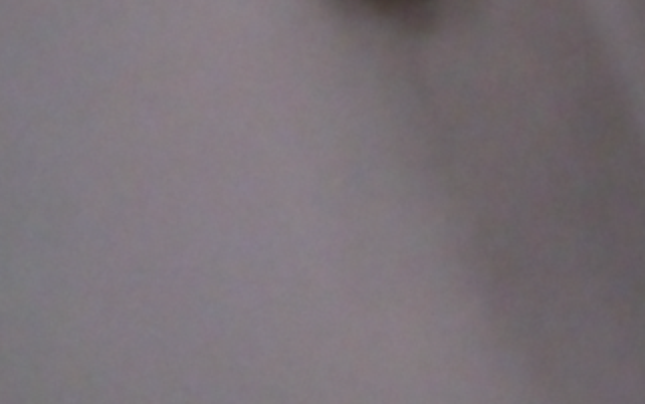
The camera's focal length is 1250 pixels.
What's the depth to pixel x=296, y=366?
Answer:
Looks like 40.3 cm.
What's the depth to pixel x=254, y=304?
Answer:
Looks like 40.7 cm.
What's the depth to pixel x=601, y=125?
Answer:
Looks like 41.2 cm.
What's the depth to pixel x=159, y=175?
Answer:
Looks like 41.5 cm.
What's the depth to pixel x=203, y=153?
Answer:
Looks like 41.6 cm.
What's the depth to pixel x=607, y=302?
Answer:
Looks like 40.2 cm.
